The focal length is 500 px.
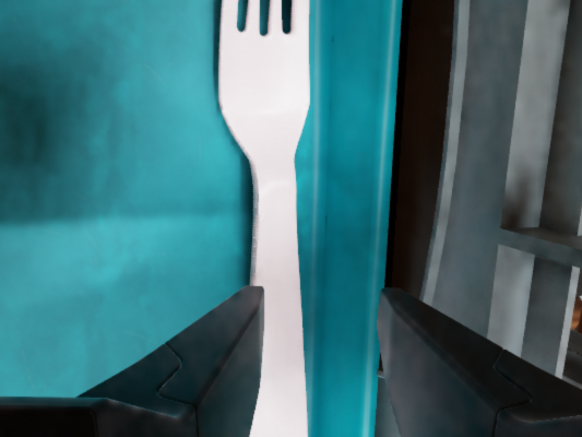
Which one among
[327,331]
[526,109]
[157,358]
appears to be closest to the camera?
[157,358]

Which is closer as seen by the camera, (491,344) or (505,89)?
(491,344)

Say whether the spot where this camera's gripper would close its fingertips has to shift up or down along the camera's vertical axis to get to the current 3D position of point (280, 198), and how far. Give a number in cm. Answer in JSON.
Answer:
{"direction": "up", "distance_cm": 2.5}

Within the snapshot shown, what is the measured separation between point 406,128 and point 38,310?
114 mm

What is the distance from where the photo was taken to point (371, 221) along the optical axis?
5.40 inches

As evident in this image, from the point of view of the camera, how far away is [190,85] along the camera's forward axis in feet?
0.40

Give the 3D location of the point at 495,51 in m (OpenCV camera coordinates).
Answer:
(0.043, -0.035, 0.105)

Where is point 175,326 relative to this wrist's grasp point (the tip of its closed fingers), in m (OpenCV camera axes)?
(-0.038, 0.008, 0.023)

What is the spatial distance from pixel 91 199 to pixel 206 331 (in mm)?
55

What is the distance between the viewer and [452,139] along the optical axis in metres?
0.12

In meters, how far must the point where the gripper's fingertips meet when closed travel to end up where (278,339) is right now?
0.03

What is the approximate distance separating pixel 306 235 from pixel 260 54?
0.05 metres

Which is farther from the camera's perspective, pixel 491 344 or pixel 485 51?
pixel 485 51

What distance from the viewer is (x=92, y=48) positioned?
11.0 centimetres

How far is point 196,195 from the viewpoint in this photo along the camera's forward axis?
5.03 inches

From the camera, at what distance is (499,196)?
107 mm

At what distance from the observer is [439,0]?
0.14 metres

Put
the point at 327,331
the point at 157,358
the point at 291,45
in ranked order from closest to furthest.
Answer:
the point at 157,358
the point at 291,45
the point at 327,331

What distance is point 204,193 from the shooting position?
0.13 metres

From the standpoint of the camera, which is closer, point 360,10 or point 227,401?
point 227,401

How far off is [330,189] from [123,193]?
56mm

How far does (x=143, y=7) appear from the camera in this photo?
113mm

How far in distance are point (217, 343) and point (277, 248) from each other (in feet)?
0.19

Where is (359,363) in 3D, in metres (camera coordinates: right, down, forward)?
(0.020, 0.043, 0.147)

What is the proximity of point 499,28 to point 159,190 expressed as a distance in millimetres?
85

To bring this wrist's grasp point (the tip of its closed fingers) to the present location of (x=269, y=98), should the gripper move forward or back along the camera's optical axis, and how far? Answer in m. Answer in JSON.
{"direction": "forward", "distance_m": 0.019}

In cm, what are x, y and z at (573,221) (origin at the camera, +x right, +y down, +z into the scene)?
(5.8, 0.1, 10.2)
